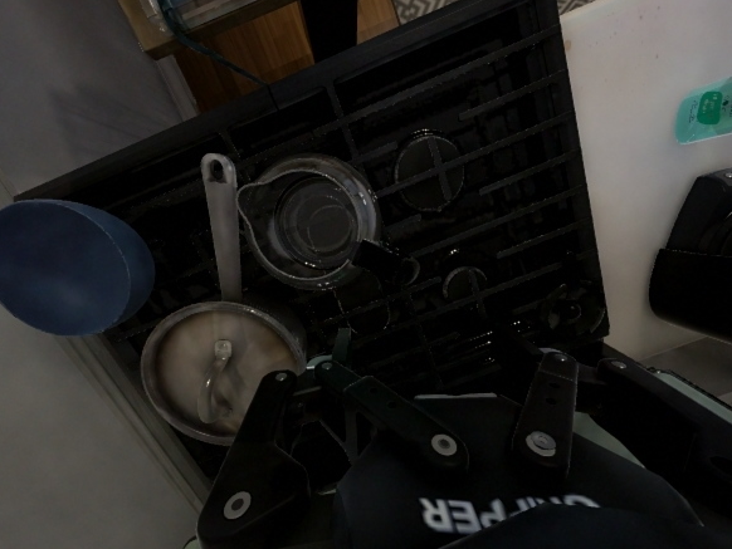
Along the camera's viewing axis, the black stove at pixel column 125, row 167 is 33.0 cm out.
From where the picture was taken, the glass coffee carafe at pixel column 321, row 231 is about 35.9 cm away.
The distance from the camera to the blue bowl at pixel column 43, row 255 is 33.0 cm.
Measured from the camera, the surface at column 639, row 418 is 9.6 cm away.
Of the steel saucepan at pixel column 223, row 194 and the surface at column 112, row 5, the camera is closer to the steel saucepan at pixel column 223, row 194.
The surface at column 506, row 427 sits 7.6 cm from the camera.
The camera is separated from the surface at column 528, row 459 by 6.1 cm.
